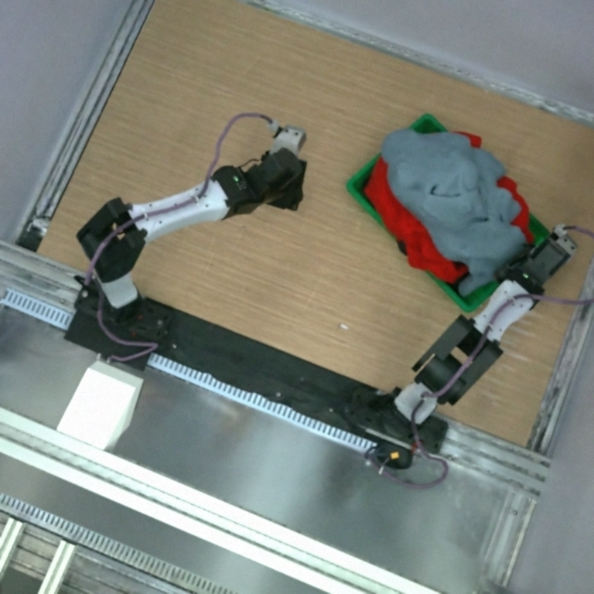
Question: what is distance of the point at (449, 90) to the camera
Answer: 6.6 ft

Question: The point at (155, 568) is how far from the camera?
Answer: 5.9 ft

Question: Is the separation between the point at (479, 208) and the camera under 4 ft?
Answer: No

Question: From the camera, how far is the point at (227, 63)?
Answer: 6.6 ft

